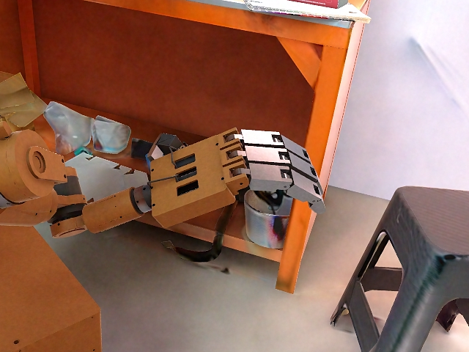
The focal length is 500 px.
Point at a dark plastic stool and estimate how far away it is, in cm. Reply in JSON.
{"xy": [441, 244], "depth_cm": 104.4}
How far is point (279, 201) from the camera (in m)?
1.619
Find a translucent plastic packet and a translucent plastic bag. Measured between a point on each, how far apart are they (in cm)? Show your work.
Translucent plastic packet: pixel (105, 131), depth ≈ 186.2 cm
Translucent plastic bag: pixel (67, 127), depth ≈ 189.8 cm
Gap in the image plane ≈ 15.6 cm
Depth gap = 189.8 − 186.2 = 3.6 cm
Straight-line distance = √(gap in the image plane² + depth gap²) = √(15.6² + 3.6²) = 16.0 cm
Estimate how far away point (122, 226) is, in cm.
180.3
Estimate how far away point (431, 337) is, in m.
1.480
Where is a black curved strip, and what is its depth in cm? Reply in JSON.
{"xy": [197, 257], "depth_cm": 163.6}
